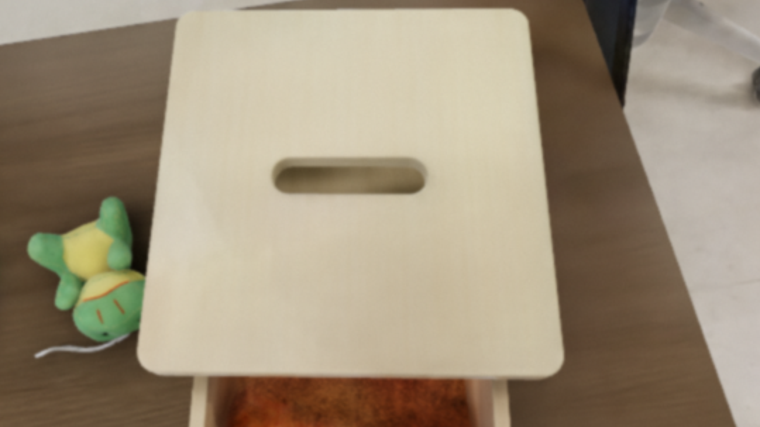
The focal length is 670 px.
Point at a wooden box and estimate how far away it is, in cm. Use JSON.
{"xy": [423, 210], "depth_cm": 24.9}
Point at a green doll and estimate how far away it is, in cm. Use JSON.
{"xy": [79, 262], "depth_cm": 33.4}
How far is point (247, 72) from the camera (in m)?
0.273
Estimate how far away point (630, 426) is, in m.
0.323
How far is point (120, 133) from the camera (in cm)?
38.9
